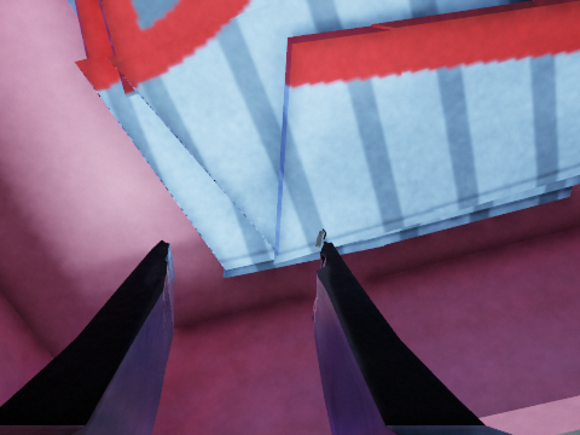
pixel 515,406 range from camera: 22 centimetres
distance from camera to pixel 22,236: 24 centimetres
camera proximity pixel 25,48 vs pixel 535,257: pixel 25,48
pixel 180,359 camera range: 27 centimetres
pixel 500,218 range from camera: 26 centimetres
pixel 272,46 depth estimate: 18 centimetres
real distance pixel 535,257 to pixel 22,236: 20 centimetres
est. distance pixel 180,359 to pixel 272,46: 14 centimetres
